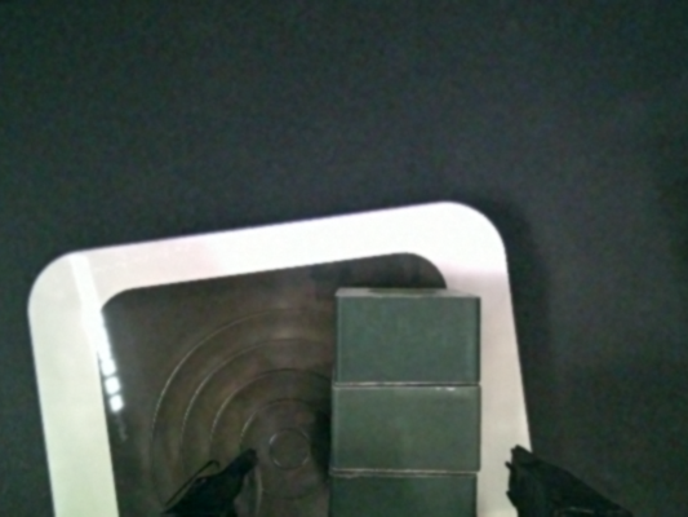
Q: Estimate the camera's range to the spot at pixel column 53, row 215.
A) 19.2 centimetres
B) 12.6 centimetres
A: A)
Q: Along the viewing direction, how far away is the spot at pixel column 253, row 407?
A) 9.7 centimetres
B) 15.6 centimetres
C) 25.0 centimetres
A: B)
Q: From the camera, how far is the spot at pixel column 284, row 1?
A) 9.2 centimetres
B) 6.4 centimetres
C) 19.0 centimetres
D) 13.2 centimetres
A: C)
